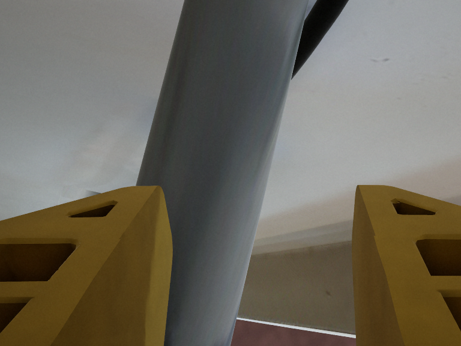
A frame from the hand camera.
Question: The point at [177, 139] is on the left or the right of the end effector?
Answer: left

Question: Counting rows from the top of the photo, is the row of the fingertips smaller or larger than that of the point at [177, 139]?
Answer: larger

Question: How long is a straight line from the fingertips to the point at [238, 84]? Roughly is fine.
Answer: 3 centimetres

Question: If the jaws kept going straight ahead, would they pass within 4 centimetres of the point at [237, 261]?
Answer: yes

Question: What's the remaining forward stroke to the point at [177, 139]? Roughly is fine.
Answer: 2 centimetres

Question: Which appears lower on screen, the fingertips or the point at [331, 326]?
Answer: the point at [331, 326]

